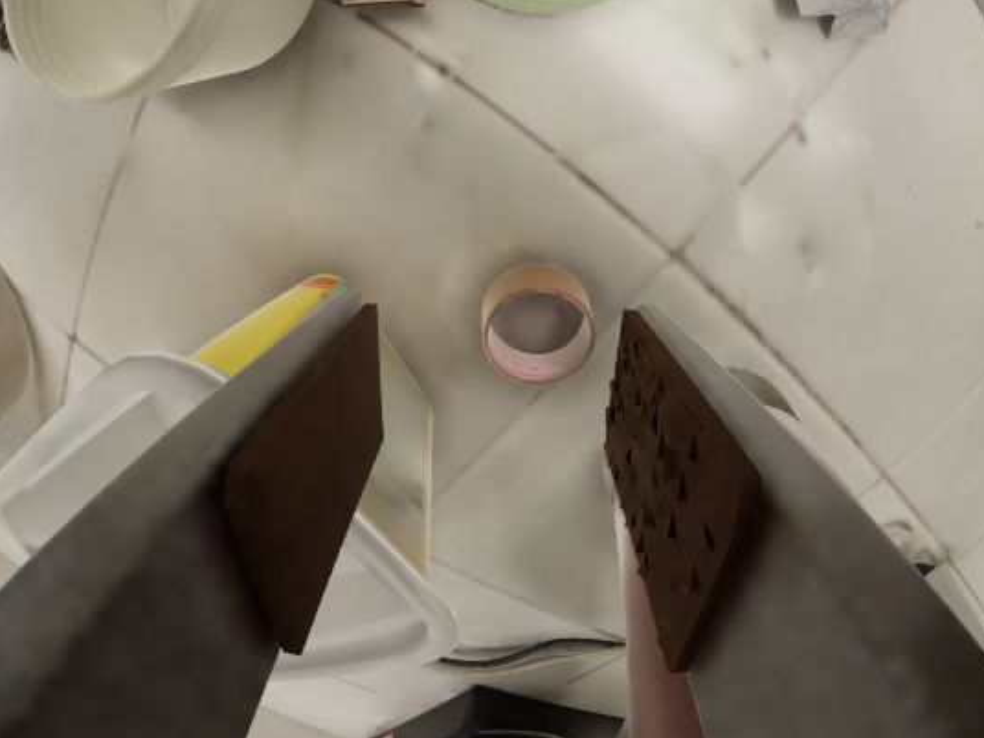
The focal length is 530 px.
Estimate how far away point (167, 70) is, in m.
0.074
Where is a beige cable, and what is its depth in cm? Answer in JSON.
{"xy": [456, 672], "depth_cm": 23.9}
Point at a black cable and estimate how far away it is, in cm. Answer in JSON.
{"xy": [570, 643], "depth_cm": 24.7}
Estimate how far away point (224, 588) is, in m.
0.037
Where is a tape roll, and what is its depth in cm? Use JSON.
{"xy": [538, 371], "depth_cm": 15.5}
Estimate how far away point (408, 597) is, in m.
0.099
